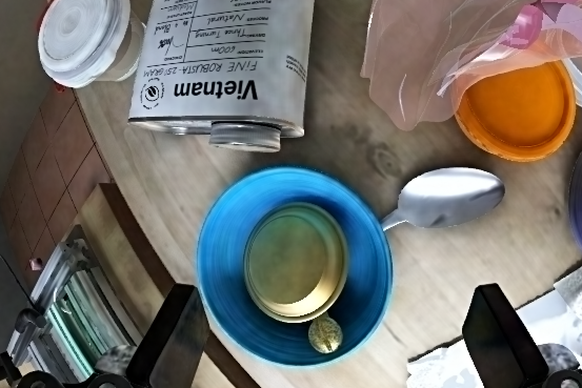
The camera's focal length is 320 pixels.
Query: Checking: how far is point (136, 84) from my camera right now (centimeters)? Answer in a sentence.
Result: It's 17.4 cm away.
Query: Checking: how far is the coffee tin at (229, 28) from my camera right now (centimeters)? Answer in a sentence.
Result: It's 16.1 cm away.
Query: Checking: how far is the spoon from my camera right now (centimeters)? Answer in a sentence.
Result: It's 19.0 cm away.
Query: Checking: how far is point (278, 309) from my camera right now (centimeters)? Answer in a sentence.
Result: It's 17.7 cm away.
